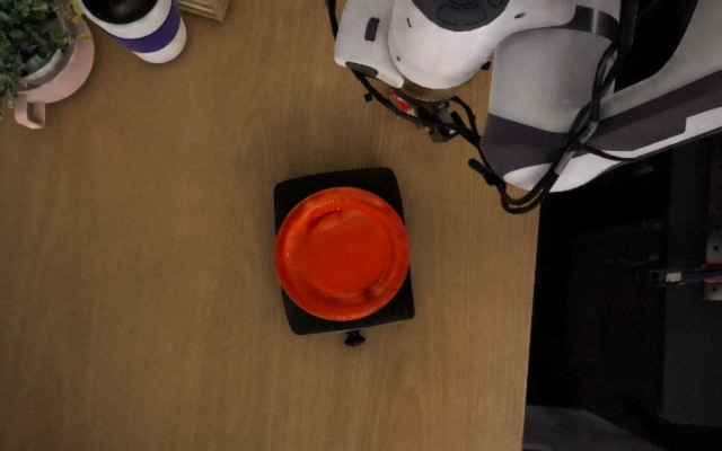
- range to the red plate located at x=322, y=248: 32.5 inches.
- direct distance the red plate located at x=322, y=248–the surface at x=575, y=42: 14.1 inches.
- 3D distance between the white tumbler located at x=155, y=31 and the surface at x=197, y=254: 10.1 inches.
